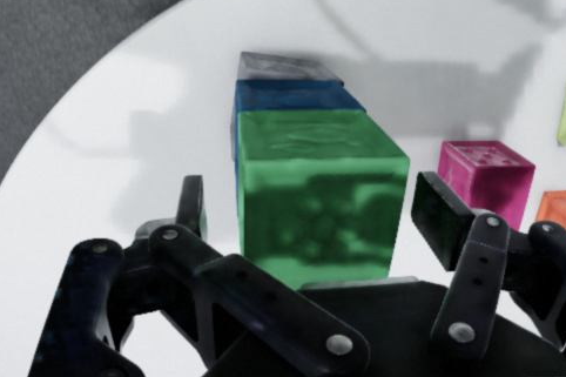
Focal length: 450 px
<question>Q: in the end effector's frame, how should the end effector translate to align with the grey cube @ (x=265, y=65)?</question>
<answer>Left 0.3 inches and up 1.0 inches</answer>
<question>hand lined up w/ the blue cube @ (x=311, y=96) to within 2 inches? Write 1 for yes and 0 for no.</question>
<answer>1</answer>
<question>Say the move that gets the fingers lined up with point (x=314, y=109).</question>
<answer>Right 0.2 inches and up 0.9 inches</answer>
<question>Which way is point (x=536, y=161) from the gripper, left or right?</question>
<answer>Right</answer>
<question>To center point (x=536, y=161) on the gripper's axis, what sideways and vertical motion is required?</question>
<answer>Right 9.0 inches and down 1.7 inches</answer>
